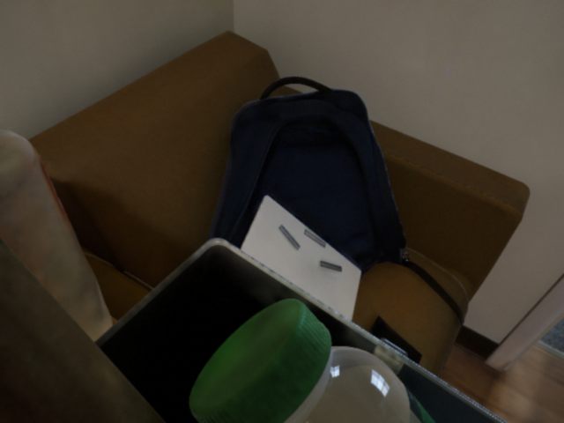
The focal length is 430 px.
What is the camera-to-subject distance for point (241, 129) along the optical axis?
0.86 metres

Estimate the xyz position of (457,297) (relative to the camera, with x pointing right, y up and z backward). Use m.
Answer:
(0.414, -0.203, -1.024)

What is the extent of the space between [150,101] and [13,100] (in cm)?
21.8

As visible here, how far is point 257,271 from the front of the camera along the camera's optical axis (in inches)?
8.99

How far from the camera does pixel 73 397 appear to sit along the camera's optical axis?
143 millimetres

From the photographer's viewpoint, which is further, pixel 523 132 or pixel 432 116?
pixel 432 116

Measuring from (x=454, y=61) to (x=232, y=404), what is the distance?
0.91 meters

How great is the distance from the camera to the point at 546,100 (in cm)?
83.3

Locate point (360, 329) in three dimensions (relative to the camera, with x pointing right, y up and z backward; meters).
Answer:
(0.037, -0.055, -0.204)

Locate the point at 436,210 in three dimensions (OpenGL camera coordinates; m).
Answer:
(0.349, 0.003, -0.979)

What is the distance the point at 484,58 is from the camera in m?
0.85

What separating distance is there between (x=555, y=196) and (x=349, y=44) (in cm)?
56.2

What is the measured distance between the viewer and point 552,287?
1.07 meters

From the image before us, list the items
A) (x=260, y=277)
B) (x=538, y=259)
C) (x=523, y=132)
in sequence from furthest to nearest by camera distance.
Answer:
(x=538, y=259) → (x=523, y=132) → (x=260, y=277)

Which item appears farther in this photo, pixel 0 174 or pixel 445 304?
pixel 445 304

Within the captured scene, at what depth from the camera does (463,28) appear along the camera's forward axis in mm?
837

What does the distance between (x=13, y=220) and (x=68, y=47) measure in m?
0.53

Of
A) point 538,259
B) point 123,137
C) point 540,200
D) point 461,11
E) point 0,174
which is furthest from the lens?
point 538,259

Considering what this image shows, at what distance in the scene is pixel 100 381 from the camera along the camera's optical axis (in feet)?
0.50

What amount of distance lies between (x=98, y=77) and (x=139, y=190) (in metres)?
0.27

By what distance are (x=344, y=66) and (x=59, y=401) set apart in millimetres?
1001

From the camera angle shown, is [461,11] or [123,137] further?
[461,11]

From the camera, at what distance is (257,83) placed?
0.96 metres
